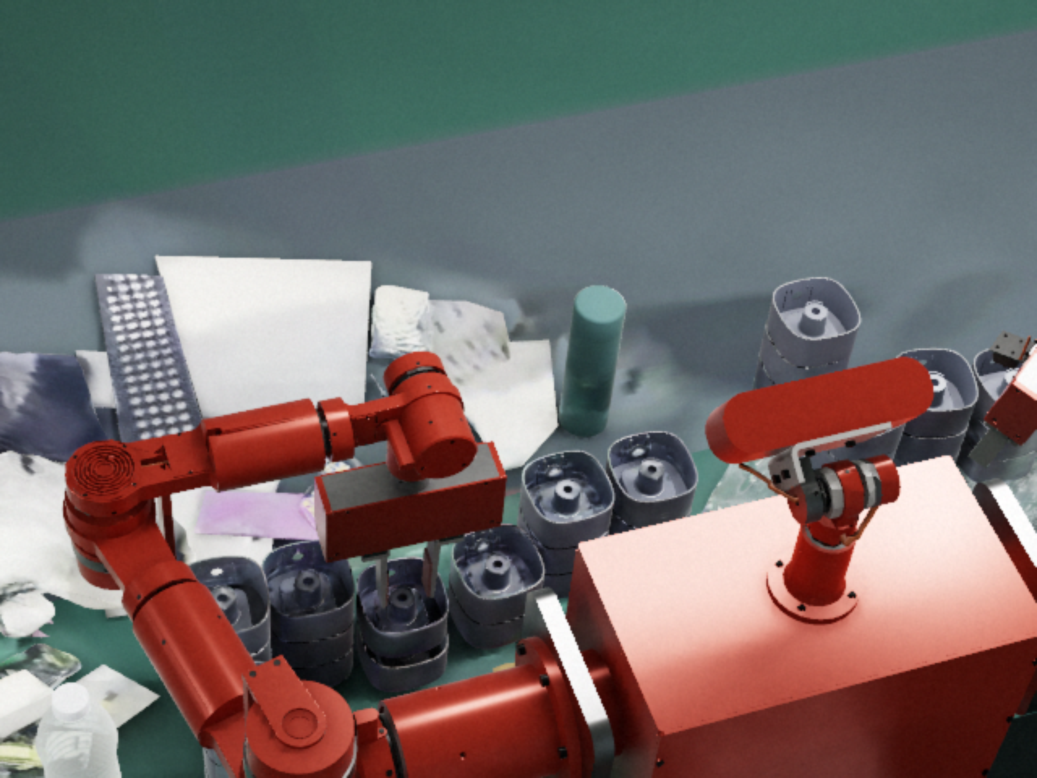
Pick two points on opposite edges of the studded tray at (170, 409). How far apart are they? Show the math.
Real size ~ 7.9 cm
Edge pixels: (107, 359), (181, 346)
Size in the image = sqrt((181 - 107)**2 + (359 - 346)**2) = 75 px
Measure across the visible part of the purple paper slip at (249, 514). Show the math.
Real size ~ 10.1 cm
Edge pixels: (199, 513), (301, 516)
Size in the image = sqrt((301 - 199)**2 + (516 - 513)**2) = 102 px
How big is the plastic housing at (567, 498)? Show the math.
Real size ~ 9.7 cm
Edge pixels: (567, 450), (567, 547)
Size in the image = 547 - 450 = 97 px
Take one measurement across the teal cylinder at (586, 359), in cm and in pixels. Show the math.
Real size ~ 5.3 cm
Edge pixels: (565, 357), (617, 364)
Size in the image = sqrt((617 - 565)**2 + (364 - 357)**2) = 52 px
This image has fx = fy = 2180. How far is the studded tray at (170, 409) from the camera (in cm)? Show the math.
Distance from the camera = focal length * real size / size in the image = 2180 * 7.9 / 75 = 229.6 cm
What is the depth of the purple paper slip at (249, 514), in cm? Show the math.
Distance from the camera = focal length * real size / size in the image = 2180 * 10.1 / 102 = 215.9 cm
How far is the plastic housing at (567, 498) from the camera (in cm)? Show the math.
Distance from the camera = focal length * real size / size in the image = 2180 * 9.7 / 97 = 218.0 cm
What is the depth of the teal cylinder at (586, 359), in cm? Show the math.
Distance from the camera = focal length * real size / size in the image = 2180 * 5.3 / 52 = 222.2 cm
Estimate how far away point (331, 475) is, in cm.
189.7
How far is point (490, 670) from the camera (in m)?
2.093
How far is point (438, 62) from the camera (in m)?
2.658
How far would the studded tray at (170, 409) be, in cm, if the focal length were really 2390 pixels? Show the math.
Distance from the camera = focal length * real size / size in the image = 2390 * 7.9 / 75 = 251.7 cm
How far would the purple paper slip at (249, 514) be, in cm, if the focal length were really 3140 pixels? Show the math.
Distance from the camera = focal length * real size / size in the image = 3140 * 10.1 / 102 = 310.9 cm
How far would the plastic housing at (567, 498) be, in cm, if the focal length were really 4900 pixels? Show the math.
Distance from the camera = focal length * real size / size in the image = 4900 * 9.7 / 97 = 490.0 cm
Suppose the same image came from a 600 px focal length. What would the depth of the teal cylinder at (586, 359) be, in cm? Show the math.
Distance from the camera = focal length * real size / size in the image = 600 * 5.3 / 52 = 61.2 cm
